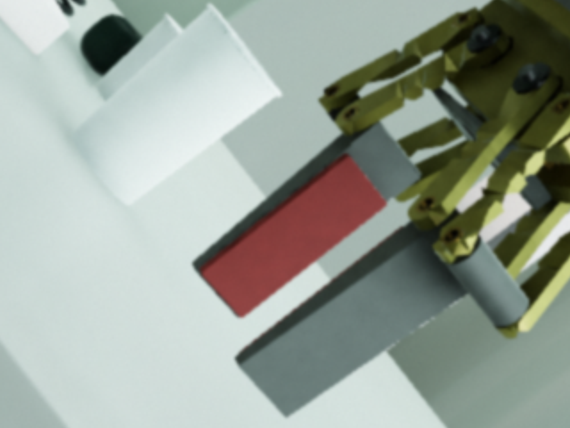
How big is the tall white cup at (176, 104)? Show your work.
Actual size ~ 9.2 cm
Opposite edges: (93, 171), (247, 48)
Size in the image = sqrt((247 - 93)**2 + (171 - 48)**2) = 197 px
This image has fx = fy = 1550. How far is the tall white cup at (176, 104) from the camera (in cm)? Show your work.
Depth = focal length * actual size / size in the image = 1550 * 9.2 / 197 = 72.4 cm
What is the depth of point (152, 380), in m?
0.541
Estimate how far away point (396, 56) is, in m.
0.464
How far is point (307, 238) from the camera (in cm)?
46.5
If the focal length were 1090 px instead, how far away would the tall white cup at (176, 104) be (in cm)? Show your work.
Depth = focal length * actual size / size in the image = 1090 * 9.2 / 197 = 50.9 cm
